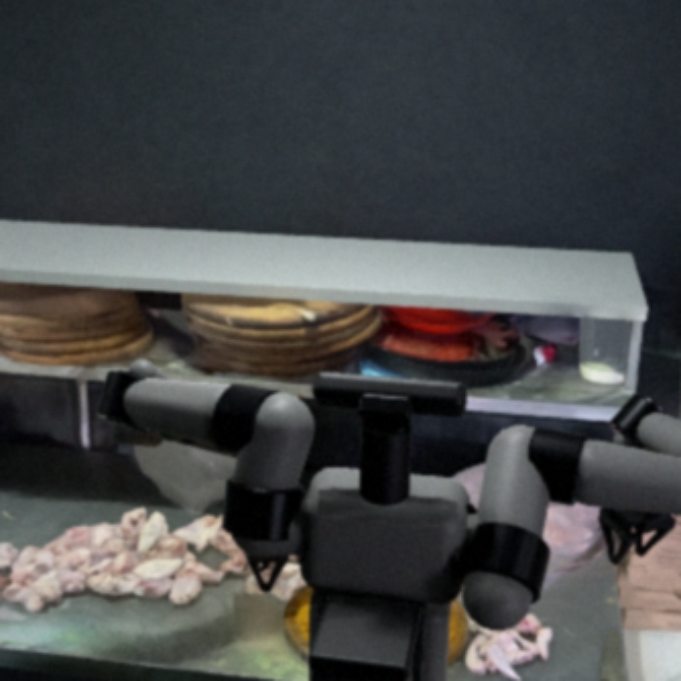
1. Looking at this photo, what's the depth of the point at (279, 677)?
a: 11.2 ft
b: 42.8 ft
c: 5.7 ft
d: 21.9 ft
c
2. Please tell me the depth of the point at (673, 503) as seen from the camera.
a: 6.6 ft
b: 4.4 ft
b
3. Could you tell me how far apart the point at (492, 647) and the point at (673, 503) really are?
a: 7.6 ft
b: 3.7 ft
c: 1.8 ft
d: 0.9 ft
c
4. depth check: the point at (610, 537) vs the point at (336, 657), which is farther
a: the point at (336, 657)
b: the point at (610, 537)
b
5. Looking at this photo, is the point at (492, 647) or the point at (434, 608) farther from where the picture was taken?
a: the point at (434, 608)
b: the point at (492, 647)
b
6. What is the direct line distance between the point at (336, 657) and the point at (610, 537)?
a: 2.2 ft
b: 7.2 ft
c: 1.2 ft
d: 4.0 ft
a
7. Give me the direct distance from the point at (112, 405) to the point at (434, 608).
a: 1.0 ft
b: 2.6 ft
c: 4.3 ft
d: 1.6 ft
d
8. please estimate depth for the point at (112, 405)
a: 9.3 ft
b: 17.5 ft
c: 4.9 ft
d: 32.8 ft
c
